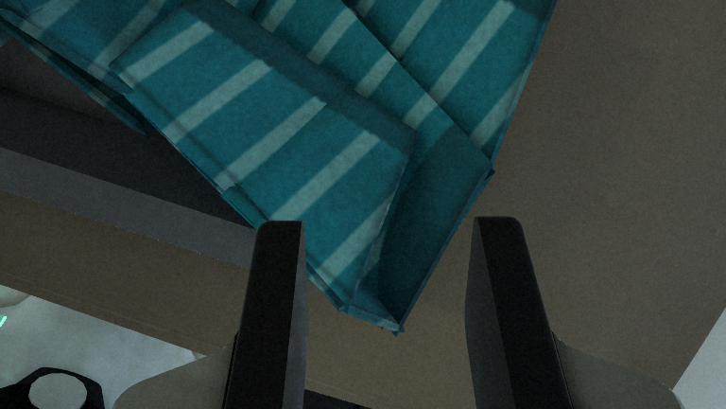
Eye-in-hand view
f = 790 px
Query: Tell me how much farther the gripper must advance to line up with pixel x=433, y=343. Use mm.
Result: ~241 millimetres
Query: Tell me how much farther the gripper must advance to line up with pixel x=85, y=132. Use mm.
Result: ~246 millimetres
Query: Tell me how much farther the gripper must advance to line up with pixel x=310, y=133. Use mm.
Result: ~173 millimetres
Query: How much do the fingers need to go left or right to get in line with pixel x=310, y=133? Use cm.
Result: left: 2.4 centimetres
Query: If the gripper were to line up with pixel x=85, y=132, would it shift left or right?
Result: left
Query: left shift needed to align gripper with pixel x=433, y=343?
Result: no
